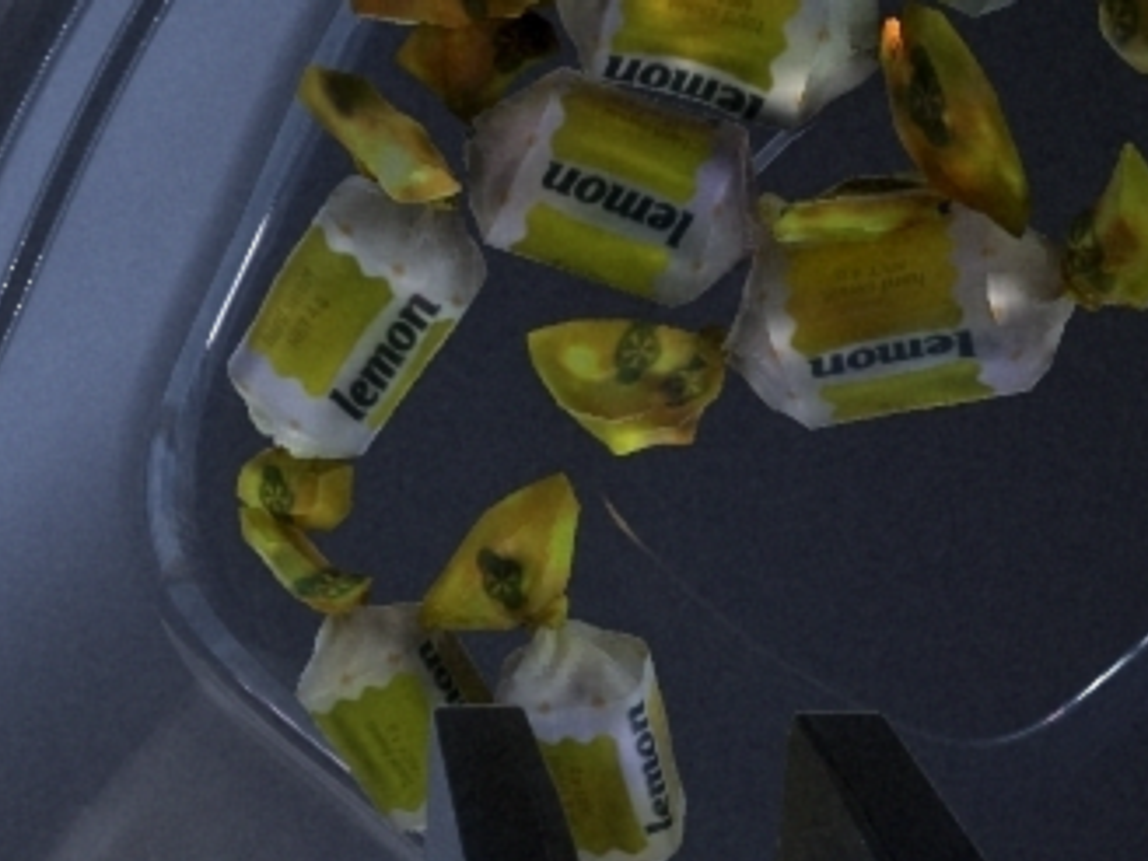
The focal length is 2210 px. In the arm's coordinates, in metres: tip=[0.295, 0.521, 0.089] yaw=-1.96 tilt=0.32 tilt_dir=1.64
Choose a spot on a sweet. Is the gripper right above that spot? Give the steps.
Sweet: at (614, 757)
Where the gripper would land: (717, 568)
Offset right in the picture ≈ -0.007 m
Offset up in the picture ≈ -0.015 m
Picture right, in the arm's axes = (cos(yaw), sin(yaw)) = (cos(-1.96), sin(-1.96)) = (-0.379, -0.925)
Picture up, in the arm's axes = (-sin(yaw), cos(yaw)) = (0.925, -0.379)
Move = offset right × picture right + offset up × picture up = -0.007 × (-0.379, -0.925) + (-0.015) × (0.925, -0.379) = (-0.011, 0.012) m
Goal = tip + move = (0.295, 0.521) + (-0.011, 0.012) = (0.284, 0.533) m
Distance to move = √((-0.011)² + 0.012²) = 0.016 m
Lined up (within 0.02 m)? 0.016 < 0.02, so yes
